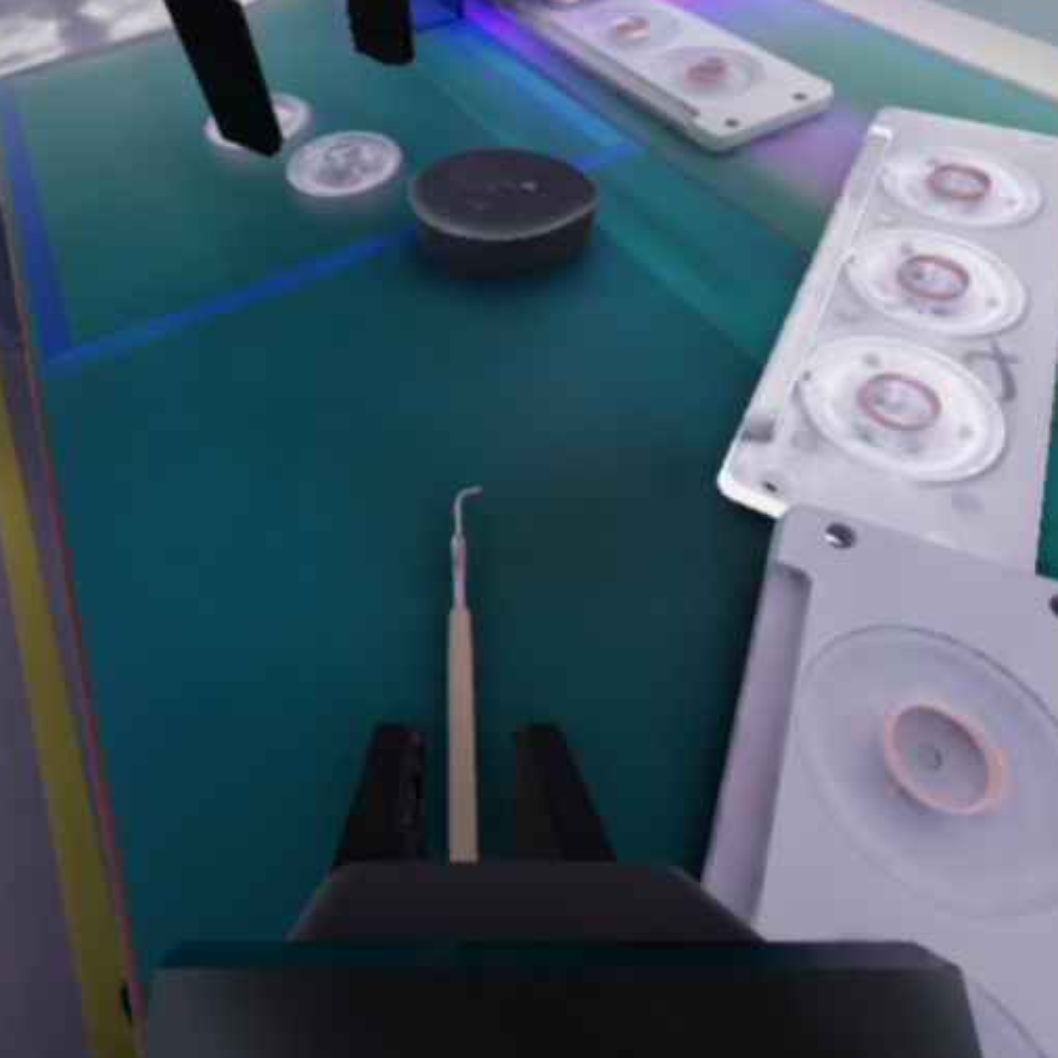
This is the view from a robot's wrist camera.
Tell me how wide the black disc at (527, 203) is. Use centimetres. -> about 7.0 cm
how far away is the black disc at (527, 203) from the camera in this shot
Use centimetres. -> about 21.0 cm
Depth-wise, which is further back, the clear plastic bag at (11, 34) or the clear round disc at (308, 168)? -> the clear plastic bag
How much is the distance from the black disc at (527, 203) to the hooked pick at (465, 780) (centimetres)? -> about 19.3 cm
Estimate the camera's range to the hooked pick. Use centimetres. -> about 12.6 cm
